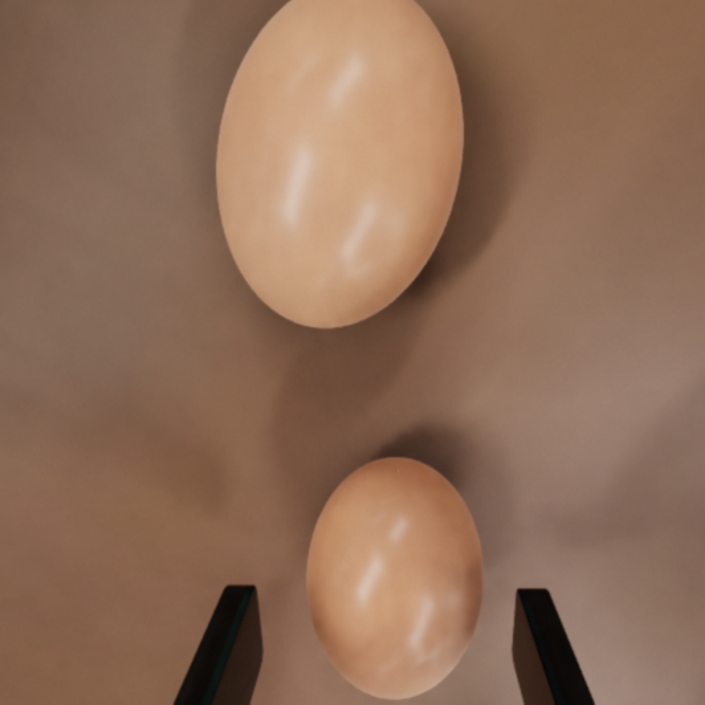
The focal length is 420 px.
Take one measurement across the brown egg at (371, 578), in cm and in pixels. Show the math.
Physical span ≈ 3.9 cm
Edges: (306, 578), (483, 578)
Apparent span = 483 - 306 = 177 px
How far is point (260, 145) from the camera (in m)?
0.060
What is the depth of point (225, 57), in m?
0.093
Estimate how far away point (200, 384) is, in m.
0.115
